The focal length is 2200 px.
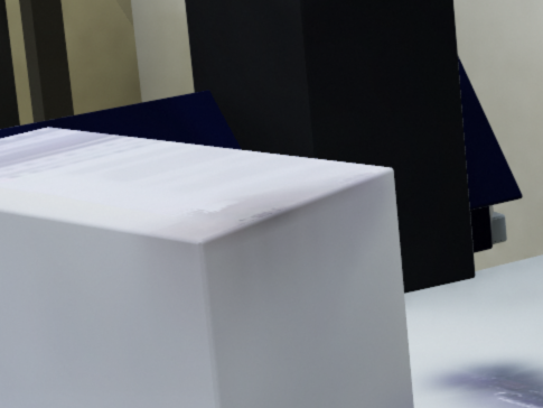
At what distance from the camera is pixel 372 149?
96.0 centimetres

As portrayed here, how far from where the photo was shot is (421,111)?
96.7 cm

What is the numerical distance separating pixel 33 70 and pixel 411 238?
1777 millimetres

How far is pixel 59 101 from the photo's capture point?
8.888 feet

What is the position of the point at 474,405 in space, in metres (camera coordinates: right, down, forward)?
(0.075, 0.074, 0.817)

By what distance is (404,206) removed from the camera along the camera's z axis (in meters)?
0.971

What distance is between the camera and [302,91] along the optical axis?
94.7cm

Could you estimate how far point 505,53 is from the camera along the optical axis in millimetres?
2432

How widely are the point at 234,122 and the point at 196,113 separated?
0.018 meters

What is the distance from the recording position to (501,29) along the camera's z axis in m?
2.431

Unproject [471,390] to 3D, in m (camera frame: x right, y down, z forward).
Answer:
(0.076, 0.070, 0.834)

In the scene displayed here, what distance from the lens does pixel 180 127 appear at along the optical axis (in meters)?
0.998

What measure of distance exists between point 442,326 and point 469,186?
0.124 meters

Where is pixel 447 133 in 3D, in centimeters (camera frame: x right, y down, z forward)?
(7.8, -3.1, 97.5)

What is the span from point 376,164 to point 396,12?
0.218 feet

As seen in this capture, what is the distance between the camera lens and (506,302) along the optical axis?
950mm

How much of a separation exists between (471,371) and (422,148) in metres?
0.144
